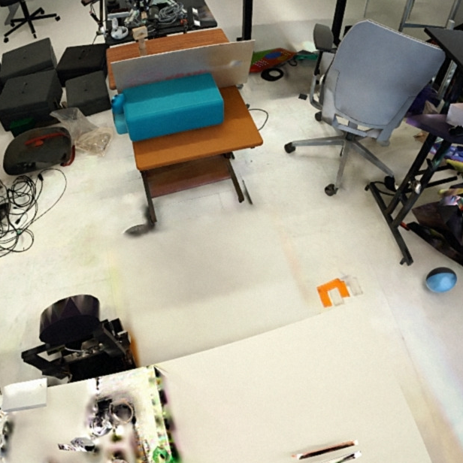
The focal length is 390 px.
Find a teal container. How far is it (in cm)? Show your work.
Pixel: (146, 102)
Opposite edges: (113, 118), (220, 96)
Size in the image = sqrt((220 - 113)^2 + (118 - 96)^2) = 109 px
Real size: about 45.9 cm
Distance = focal length * real size / size in the image = 390 * 45.9 / 109 = 164.2 cm
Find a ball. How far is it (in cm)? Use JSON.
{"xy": [440, 278], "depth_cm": 169.2}
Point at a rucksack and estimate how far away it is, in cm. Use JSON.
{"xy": [53, 143], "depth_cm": 221.6}
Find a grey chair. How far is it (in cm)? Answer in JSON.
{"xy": [359, 78], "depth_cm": 155.9}
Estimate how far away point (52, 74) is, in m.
2.526
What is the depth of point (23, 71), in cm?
257.6
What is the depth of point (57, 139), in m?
2.236
